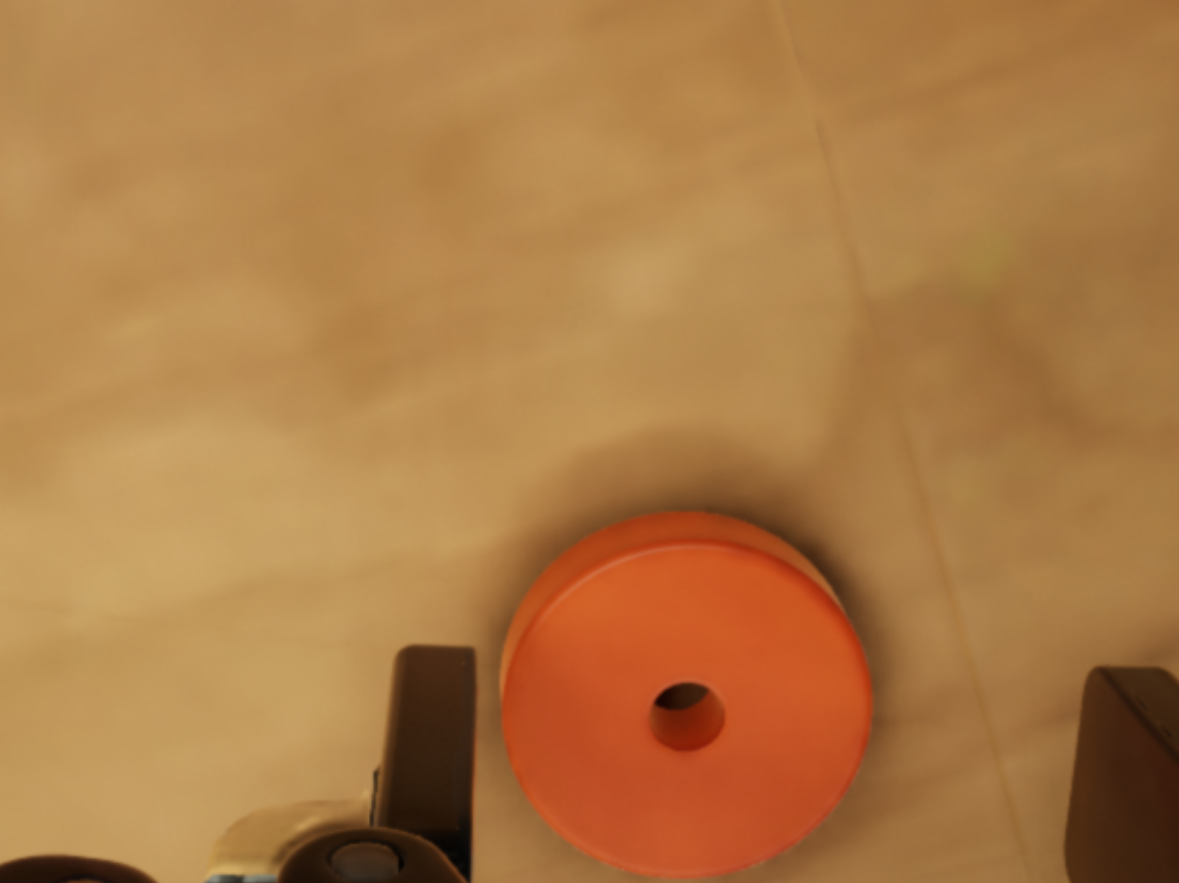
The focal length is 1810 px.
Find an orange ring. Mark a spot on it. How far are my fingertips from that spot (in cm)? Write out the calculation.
Where the fingertips would meet: at (765, 730), depth ≈ 17.0 cm
Orange ring: at (744, 619), depth ≈ 17.6 cm
Ahead = object depth - fingertip depth = 17.6 - 17.0 = 0.6 cm
Right of the fingertips ≈ -0.1 cm
Down from the fingertips ≈ -1.0 cm
Distance = √(ahead² + right² + down²) = √(0.6² + (-0.1)² + (-1.0)²) = 1.2 cm
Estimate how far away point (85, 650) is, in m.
0.190
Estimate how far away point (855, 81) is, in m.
0.173
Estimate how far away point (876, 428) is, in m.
0.182
